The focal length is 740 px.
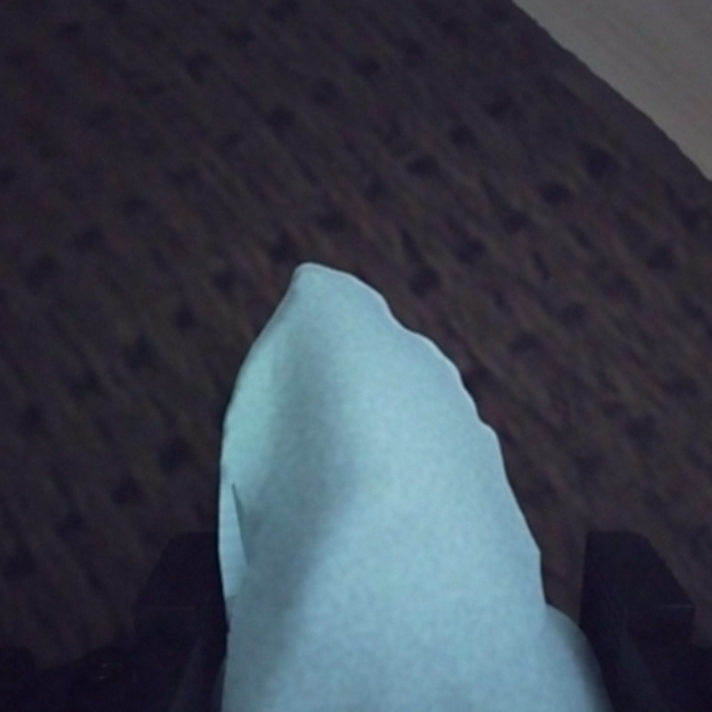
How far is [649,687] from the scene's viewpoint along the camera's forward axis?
75mm

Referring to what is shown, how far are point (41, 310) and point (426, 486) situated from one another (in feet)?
0.371

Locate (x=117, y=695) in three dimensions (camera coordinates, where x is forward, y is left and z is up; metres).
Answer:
(0.069, 0.022, -0.032)

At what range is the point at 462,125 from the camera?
16.8 cm

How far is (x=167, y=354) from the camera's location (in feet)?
0.500

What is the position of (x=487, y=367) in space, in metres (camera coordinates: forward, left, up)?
(0.149, -0.027, -0.002)

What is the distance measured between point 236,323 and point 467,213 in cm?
5.5

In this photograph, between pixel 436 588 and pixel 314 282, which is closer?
pixel 436 588

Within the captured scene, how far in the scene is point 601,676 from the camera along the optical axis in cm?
9.1

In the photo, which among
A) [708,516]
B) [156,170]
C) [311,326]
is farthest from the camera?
[156,170]

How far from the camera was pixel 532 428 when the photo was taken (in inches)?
5.68

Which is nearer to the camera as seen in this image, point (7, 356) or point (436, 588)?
point (436, 588)

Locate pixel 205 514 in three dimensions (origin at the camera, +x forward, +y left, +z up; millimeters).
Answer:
(141, 29, -30)

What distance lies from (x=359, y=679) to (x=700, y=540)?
0.305ft

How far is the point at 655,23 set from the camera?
33.3 cm

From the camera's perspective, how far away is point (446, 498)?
2.89 inches

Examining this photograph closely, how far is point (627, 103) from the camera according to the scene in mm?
168

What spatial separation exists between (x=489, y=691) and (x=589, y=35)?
32.9 cm

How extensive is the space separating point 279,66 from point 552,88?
0.206 feet

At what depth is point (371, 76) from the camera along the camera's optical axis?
0.568ft

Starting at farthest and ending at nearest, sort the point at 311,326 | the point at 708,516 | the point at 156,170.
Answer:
1. the point at 156,170
2. the point at 708,516
3. the point at 311,326

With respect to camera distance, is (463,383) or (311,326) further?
(463,383)

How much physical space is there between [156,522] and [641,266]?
4.36 inches
